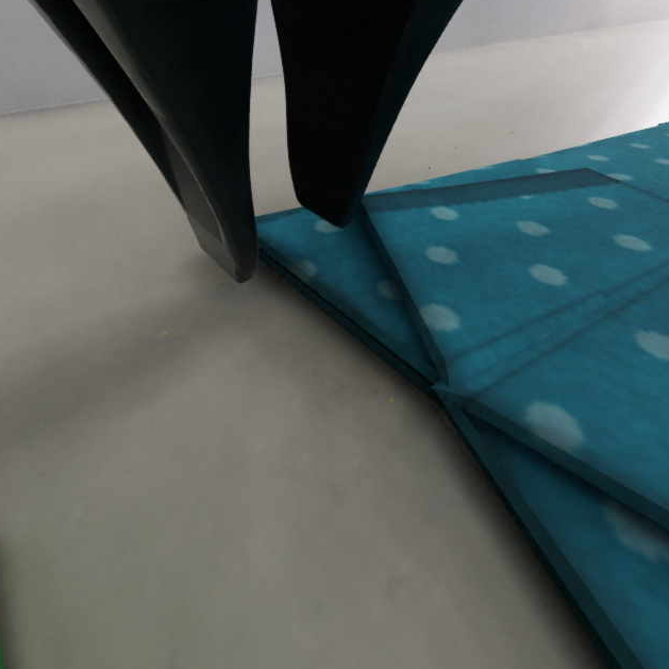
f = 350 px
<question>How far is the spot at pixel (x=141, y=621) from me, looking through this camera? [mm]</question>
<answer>53 mm</answer>
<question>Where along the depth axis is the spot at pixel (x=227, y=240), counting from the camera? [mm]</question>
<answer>67 mm</answer>
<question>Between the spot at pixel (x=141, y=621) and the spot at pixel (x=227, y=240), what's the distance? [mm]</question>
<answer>62 mm</answer>
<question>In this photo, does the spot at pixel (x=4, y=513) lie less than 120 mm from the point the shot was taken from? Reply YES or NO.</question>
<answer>YES</answer>
